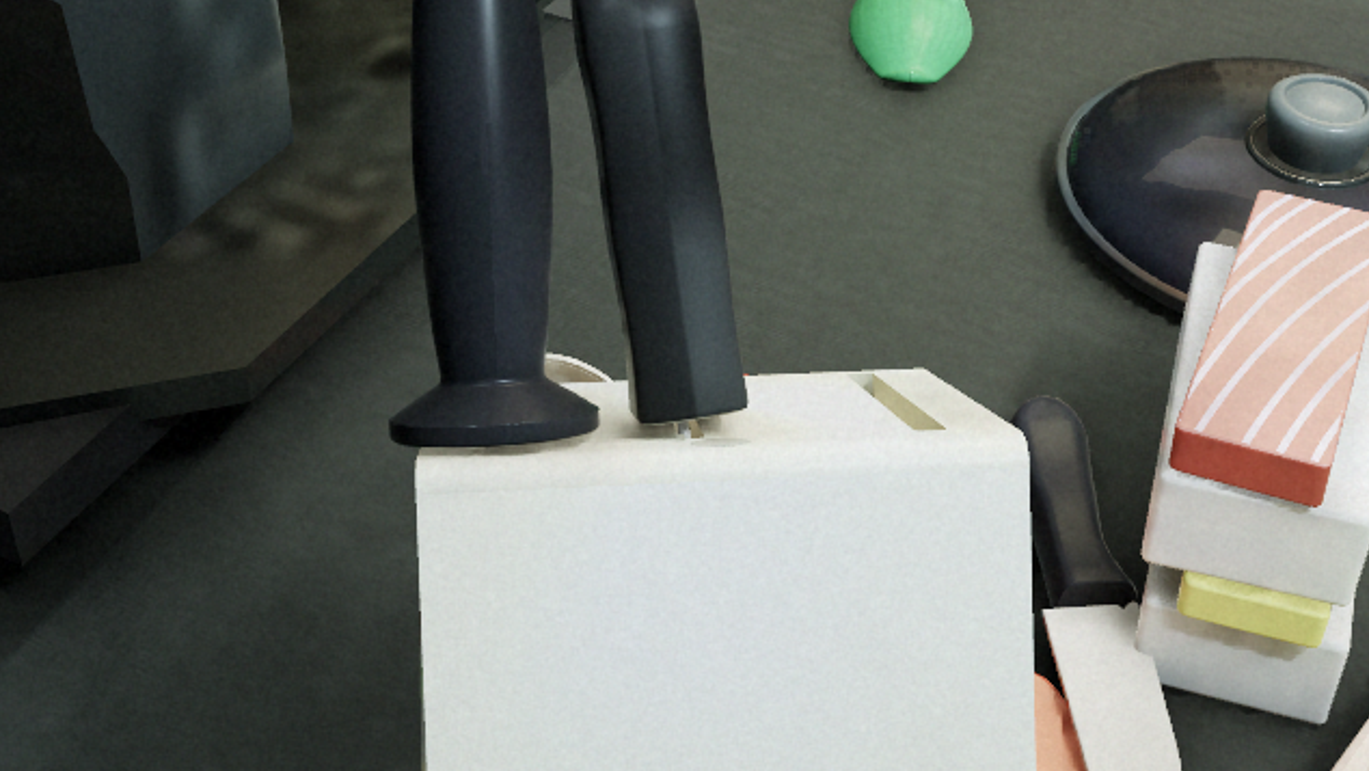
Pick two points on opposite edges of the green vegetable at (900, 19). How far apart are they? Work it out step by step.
Physical size ≈ 3.4 cm
Opposite edges: (848, 19), (968, 19)
Size in pixels = 968 - 848 = 120 px
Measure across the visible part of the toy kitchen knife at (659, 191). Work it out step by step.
Physical size ≈ 1.4 cm
Opposite edges: (600, 200), (718, 183)
Size in pixels = √((718 - 600)² + (200 - 183)²) = 119 px
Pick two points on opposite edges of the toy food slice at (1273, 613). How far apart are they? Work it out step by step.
Physical size ≈ 2.6 cm
Opposite edges: (1178, 590), (1325, 627)
Size in pixels = √((1325 - 1178)² + (627 - 590)²) = 152 px
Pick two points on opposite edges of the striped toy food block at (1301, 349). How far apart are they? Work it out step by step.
Physical size ≈ 2.6 cm
Opposite edges: (1210, 326), (1357, 364)
Size in pixels = √((1357 - 1210)² + (364 - 326)²) = 152 px
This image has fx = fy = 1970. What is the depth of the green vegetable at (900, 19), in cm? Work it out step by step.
Depth = focal length × physical size / size in pixels = 1970 × 3.4 / 120 = 55.8 cm
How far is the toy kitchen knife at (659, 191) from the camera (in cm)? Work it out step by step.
Depth = focal length × physical size / size in pixels = 1970 × 1.4 / 119 = 23.2 cm
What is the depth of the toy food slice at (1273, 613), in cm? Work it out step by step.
Depth = focal length × physical size / size in pixels = 1970 × 2.6 / 152 = 33.7 cm
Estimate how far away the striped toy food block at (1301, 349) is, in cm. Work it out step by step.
Depth = focal length × physical size / size in pixels = 1970 × 2.6 / 152 = 33.7 cm
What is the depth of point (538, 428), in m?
0.219
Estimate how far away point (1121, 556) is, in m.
0.397
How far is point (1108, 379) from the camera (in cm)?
44.0
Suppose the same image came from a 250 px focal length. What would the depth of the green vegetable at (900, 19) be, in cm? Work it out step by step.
Depth = focal length × physical size / size in pixels = 250 × 3.4 / 120 = 7.1 cm
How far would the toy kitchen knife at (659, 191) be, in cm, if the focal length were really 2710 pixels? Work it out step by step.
Depth = focal length × physical size / size in pixels = 2710 × 1.4 / 119 = 31.9 cm
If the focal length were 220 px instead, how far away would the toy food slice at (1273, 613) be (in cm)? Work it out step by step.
Depth = focal length × physical size / size in pixels = 220 × 2.6 / 152 = 3.8 cm
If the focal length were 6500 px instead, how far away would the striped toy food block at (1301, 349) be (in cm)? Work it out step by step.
Depth = focal length × physical size / size in pixels = 6500 × 2.6 / 152 = 111.2 cm
